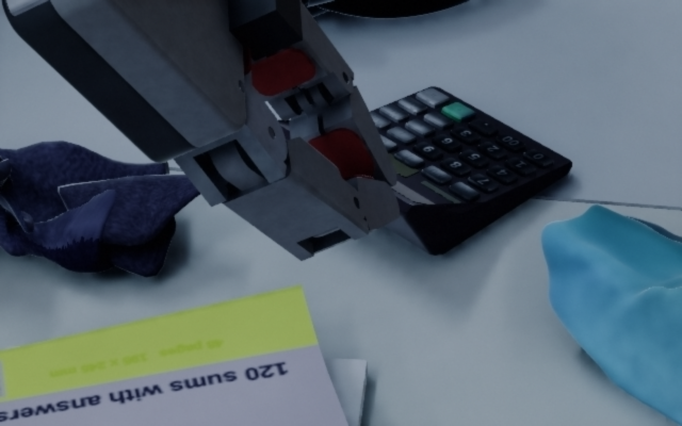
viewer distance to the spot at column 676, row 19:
1270 millimeters
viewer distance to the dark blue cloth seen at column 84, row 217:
1076 millimeters
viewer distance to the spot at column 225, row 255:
1094 millimeters
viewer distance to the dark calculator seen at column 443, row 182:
1099 millimeters
